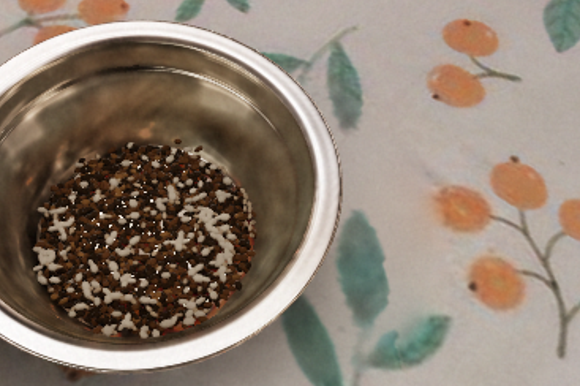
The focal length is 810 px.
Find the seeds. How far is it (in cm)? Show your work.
Position in the image: (138, 233)
Edges: (124, 217), (162, 244)
Span in pixels = √((162 - 124)² + (244 - 217)²) = 47 px
True span ≈ 1.8 cm
Depth = focal length · true span / span in pixels = 810 · 1.8 / 47 = 31.0 cm
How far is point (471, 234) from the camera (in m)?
0.304
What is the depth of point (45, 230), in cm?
29.7
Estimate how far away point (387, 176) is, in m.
0.317
